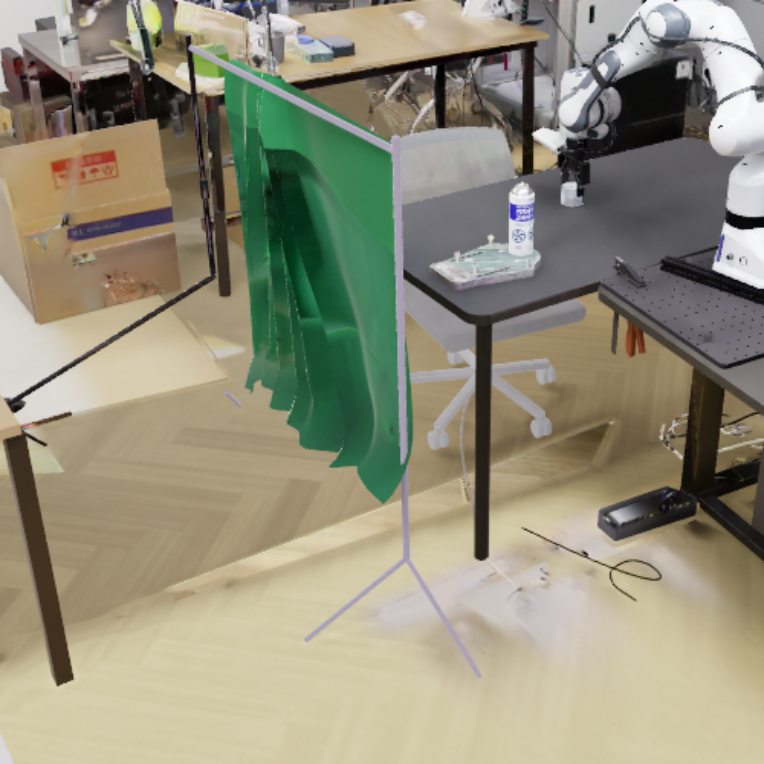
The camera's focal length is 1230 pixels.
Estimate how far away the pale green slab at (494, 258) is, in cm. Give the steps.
Real size ≈ 29.0 cm
Endpoints: (429, 271), (537, 251)
Apparent size = √((537 - 429)² + (271 - 251)²) = 110 px
Depth = focal length × real size / apparent size = 1230 × 29.0 / 110 = 324.3 cm
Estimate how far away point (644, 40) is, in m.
3.003
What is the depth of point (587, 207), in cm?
343.2
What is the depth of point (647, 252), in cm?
316.2
